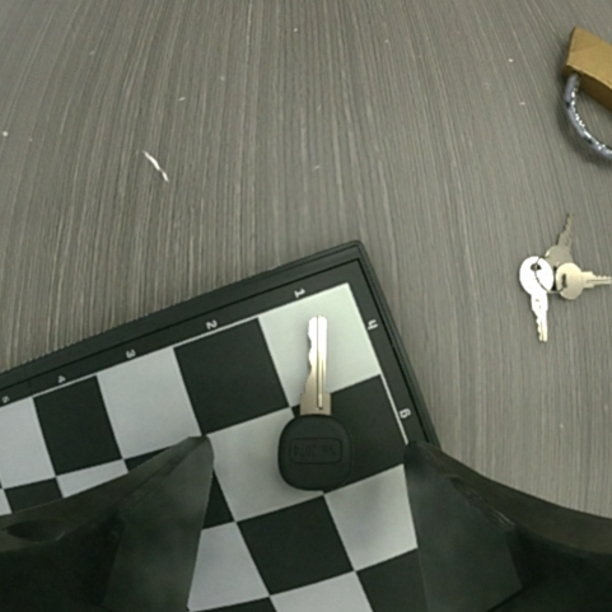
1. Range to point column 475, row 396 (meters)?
Around 0.167 meters.
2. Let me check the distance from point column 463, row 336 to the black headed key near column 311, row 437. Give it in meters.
Around 0.081 meters.
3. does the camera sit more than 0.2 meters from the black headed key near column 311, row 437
No.
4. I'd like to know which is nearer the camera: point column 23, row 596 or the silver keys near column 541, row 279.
Point column 23, row 596.
